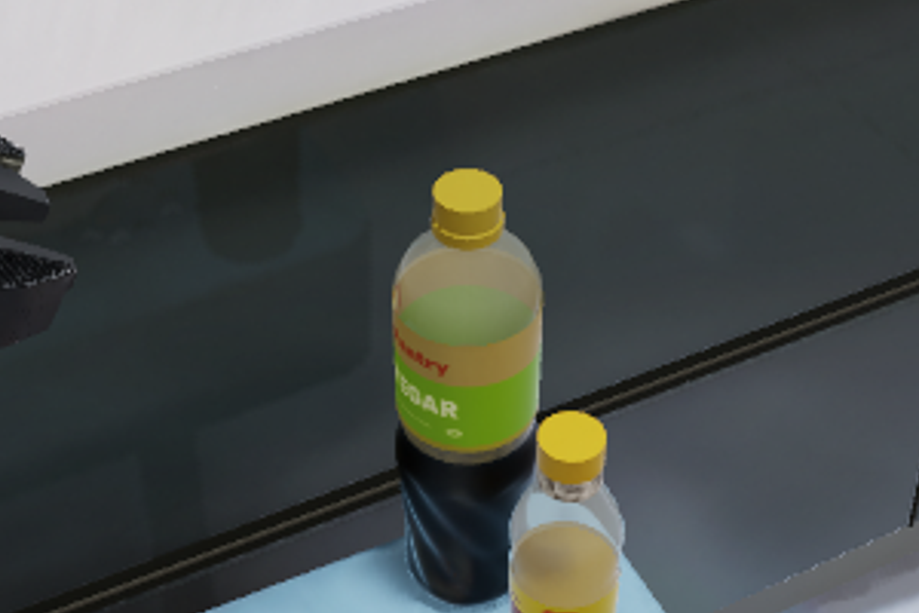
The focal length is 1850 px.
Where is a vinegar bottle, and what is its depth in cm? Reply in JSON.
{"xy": [485, 427], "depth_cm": 82.3}
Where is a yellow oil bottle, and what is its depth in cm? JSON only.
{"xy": [568, 586], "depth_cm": 74.9}
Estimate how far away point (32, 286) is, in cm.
58.5
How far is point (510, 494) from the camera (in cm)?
86.0
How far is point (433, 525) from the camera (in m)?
0.872
